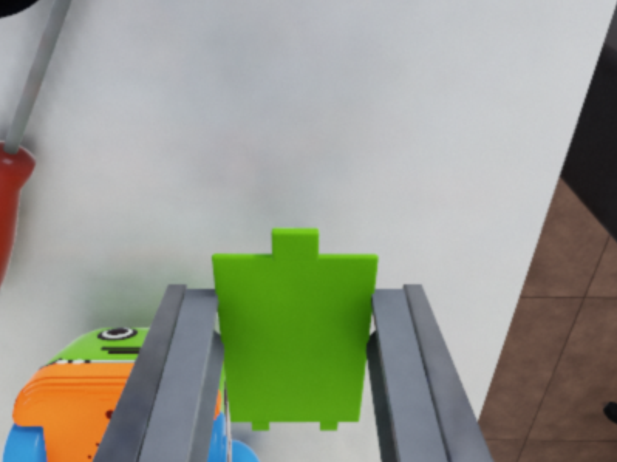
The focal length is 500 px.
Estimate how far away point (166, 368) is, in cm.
9.6
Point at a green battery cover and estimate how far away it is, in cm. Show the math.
Position in the image: (294, 356)
Endpoints: (219, 329), (369, 329)
Span in the image = 369 - 219 = 150 px
Real span ≈ 3.6 cm
Depth = focal length × real span / span in the image = 500 × 3.6 / 150 = 12.0 cm
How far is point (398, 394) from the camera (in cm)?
9.1
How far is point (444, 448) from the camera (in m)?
0.082
